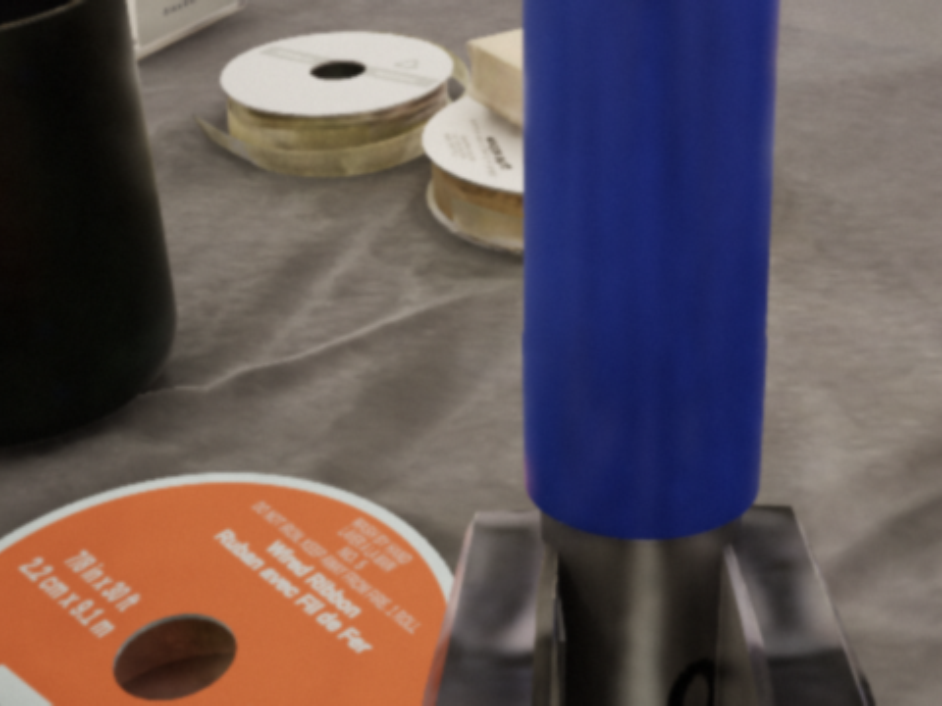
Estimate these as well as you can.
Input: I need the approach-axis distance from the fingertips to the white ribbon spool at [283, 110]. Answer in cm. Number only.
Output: 36.2
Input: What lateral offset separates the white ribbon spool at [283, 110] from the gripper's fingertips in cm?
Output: left by 10.7
